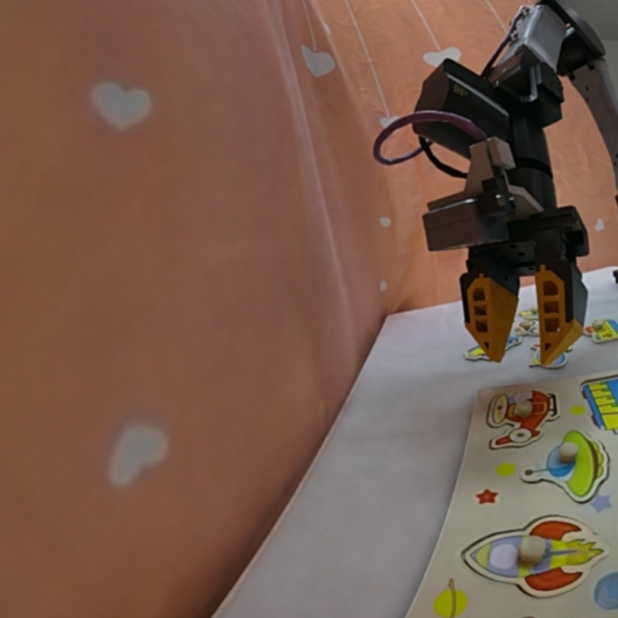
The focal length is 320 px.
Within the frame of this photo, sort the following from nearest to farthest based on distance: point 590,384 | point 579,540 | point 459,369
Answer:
point 579,540
point 590,384
point 459,369

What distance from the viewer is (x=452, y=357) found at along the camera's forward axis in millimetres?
361

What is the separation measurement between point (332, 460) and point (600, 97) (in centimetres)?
55.7

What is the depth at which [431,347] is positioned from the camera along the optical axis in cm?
41.9

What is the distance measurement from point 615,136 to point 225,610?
0.623 metres

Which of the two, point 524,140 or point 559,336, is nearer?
point 559,336

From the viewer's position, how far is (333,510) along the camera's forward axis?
6.71 inches

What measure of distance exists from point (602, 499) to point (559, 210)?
170 millimetres

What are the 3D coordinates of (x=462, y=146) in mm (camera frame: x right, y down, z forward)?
(115, -120, 196)

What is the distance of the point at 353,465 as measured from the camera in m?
0.213

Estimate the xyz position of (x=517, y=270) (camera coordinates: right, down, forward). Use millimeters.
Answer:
(170, -30, 220)

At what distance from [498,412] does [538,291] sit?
0.323 ft

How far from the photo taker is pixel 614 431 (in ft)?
0.414

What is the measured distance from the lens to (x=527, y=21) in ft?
0.665

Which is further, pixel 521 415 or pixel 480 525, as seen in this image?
pixel 521 415

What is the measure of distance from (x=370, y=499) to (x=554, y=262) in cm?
18.6

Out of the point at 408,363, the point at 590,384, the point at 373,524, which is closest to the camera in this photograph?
the point at 373,524

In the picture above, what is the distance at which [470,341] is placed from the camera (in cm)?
39.3

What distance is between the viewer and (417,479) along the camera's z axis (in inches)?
6.97

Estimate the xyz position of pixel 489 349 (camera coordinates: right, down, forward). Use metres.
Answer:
(0.131, 0.030, 0.205)

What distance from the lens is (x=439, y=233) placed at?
0.167 meters

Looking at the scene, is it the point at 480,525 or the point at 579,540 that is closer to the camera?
the point at 579,540

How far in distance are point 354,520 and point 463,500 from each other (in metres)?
0.063
